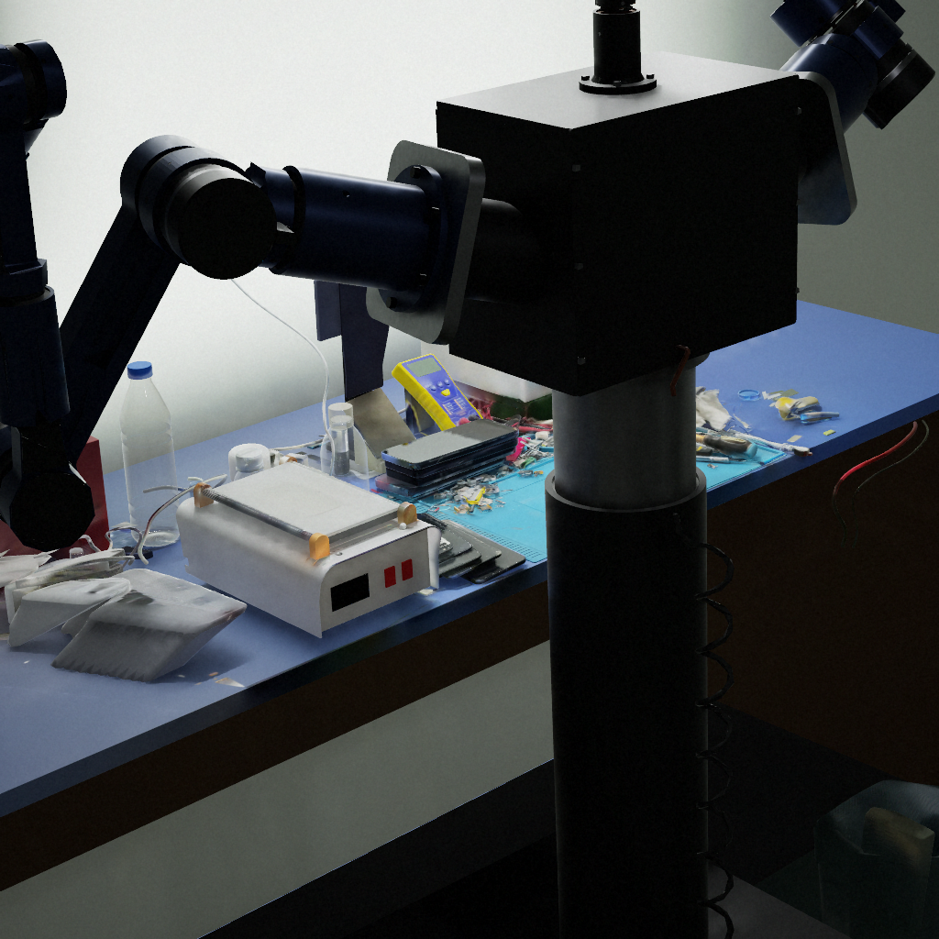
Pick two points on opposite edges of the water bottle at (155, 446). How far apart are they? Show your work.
True size ≈ 5.9 cm
Endpoints: (122, 450), (173, 445)
Apparent size = √((173 - 122)² + (450 - 445)²) = 51 px
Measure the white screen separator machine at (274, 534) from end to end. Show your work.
True size ≈ 28.7 cm
Endpoints: (187, 499), (417, 591)
Apparent size = √((417 - 187)² + (591 - 499)²) = 248 px
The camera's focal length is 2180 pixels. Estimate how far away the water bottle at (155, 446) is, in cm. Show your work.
Distance = focal length · true size / apparent size = 2180 · 5.9 / 51 = 252.2 cm
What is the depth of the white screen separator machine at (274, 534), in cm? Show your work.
Distance = focal length · true size / apparent size = 2180 · 28.7 / 248 = 252.3 cm
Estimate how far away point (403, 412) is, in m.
2.984
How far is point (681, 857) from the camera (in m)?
2.219
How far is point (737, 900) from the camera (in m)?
2.507
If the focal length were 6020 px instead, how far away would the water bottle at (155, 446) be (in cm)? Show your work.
Distance = focal length · true size / apparent size = 6020 · 5.9 / 51 = 696.4 cm
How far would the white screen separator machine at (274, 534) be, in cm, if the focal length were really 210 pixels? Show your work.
Distance = focal length · true size / apparent size = 210 · 28.7 / 248 = 24.3 cm
